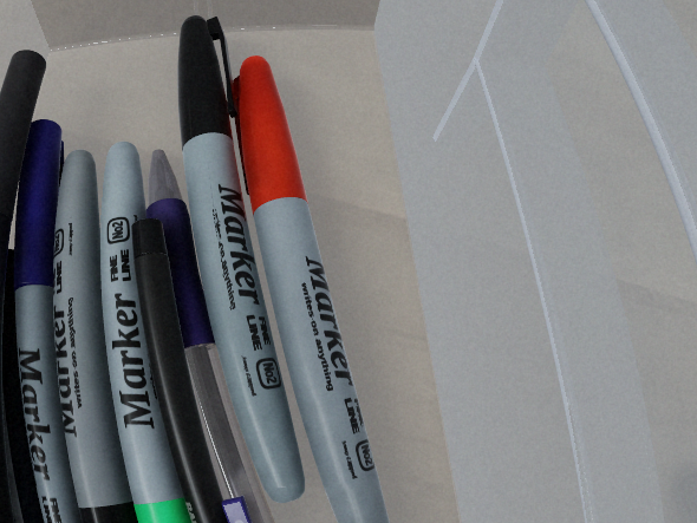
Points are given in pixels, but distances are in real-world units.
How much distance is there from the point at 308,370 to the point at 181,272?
0.119ft

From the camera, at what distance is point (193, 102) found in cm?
12.0

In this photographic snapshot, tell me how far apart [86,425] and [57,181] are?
2.49 inches

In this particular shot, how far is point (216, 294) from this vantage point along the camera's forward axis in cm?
10.5

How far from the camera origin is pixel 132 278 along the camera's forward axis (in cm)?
10.3

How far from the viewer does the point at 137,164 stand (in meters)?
0.117

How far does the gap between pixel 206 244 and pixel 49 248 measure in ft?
0.136

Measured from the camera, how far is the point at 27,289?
3.89 inches

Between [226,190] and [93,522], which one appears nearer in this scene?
[93,522]

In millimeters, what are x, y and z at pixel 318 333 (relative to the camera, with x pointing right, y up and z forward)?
(-6, -15, 103)

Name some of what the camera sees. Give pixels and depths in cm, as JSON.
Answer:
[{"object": "red-capped marker", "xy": [334, 418], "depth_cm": 9.7}, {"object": "grey marker", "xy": [269, 448], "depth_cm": 9.5}]

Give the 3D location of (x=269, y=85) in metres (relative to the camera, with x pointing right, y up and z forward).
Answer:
(-0.022, 0.047, 0.126)

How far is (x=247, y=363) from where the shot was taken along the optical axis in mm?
100

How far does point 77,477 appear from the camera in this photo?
8.7 cm

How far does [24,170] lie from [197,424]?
79 mm

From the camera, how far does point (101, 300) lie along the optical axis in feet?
0.344
